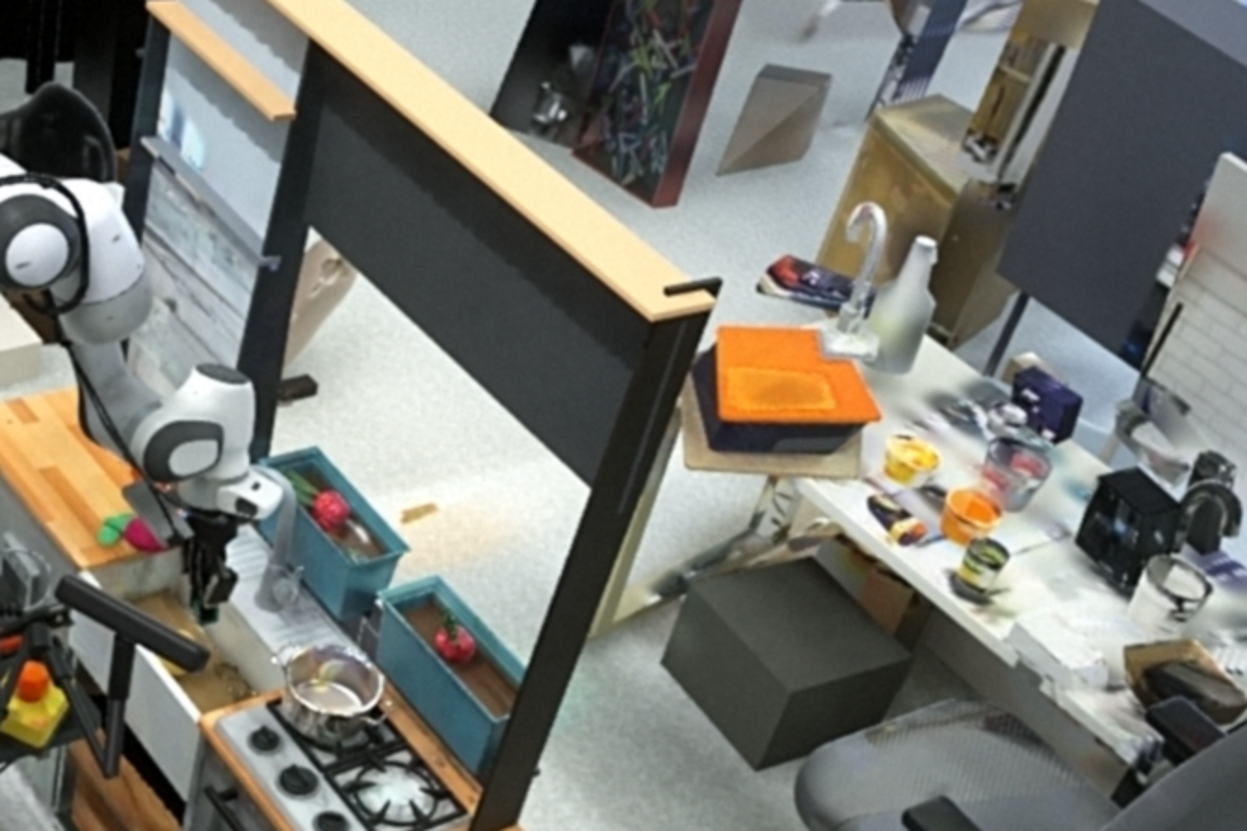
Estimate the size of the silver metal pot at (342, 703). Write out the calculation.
Real size ≈ 13.1 cm
Edge pixels: (282, 705), (375, 667)
Size in pixels = √((375 - 282)² + (705 - 667)²) = 100 px
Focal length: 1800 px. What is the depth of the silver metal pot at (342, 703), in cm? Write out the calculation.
Depth = focal length · real size / size in pixels = 1800 · 13.1 / 100 = 235.8 cm
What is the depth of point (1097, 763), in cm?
355.3
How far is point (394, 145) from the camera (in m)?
2.165
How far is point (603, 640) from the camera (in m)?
3.612
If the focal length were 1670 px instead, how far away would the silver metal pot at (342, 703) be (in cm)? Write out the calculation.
Depth = focal length · real size / size in pixels = 1670 · 13.1 / 100 = 218.8 cm
